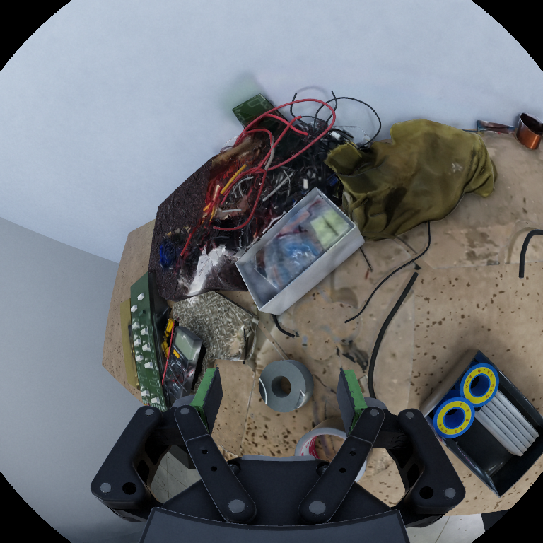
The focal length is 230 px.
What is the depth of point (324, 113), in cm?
32.8
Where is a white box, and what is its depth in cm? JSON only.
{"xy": [350, 240], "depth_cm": 30.4}
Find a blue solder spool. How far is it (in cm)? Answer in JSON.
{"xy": [441, 421], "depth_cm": 16.7}
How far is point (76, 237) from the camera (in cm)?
107.7
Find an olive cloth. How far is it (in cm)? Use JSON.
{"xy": [409, 167], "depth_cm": 25.7}
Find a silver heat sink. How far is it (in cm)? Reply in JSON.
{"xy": [487, 415], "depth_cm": 14.6}
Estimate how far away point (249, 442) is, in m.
0.33
